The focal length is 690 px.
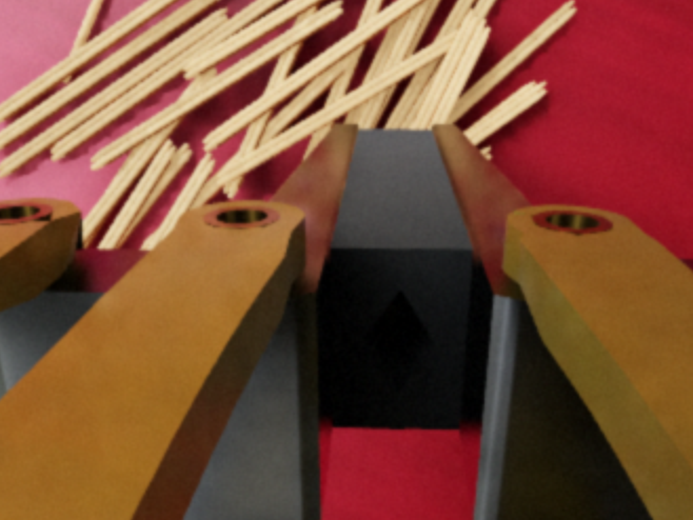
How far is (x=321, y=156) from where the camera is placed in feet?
0.33

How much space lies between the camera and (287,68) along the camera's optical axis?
0.446 feet

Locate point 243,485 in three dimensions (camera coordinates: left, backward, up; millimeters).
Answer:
(9, -57, -19)

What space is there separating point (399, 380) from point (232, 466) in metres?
0.02

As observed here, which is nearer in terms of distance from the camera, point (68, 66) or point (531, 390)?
point (531, 390)

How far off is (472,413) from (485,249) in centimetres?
1.5

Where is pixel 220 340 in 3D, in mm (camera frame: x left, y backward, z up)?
(6, -34, -4)

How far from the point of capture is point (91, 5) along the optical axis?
14.0 centimetres

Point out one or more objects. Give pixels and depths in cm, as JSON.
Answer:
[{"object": "light-tan wooden stick", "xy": [129, 209], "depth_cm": 13.8}]

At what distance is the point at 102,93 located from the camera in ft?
0.46

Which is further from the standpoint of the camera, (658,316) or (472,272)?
(472,272)

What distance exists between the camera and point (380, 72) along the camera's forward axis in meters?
0.14

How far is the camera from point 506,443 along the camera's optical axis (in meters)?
0.06

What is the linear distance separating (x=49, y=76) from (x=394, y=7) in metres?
0.07

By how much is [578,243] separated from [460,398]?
0.03 meters

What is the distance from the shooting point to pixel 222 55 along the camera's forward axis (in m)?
0.14

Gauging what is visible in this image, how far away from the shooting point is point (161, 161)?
138 millimetres
